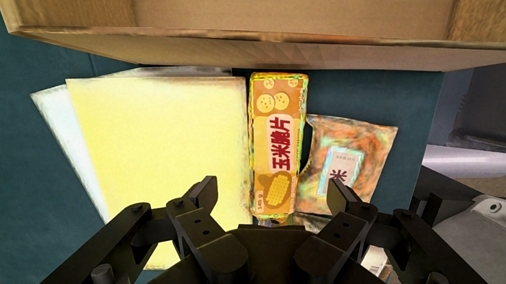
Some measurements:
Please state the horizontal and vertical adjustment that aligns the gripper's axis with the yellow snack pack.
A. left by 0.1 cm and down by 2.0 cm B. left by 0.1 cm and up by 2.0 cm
B.

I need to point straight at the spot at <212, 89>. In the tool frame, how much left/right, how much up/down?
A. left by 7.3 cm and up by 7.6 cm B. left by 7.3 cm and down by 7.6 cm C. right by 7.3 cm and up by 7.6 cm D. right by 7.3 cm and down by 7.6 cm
A.

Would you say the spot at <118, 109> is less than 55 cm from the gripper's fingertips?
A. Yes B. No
A.

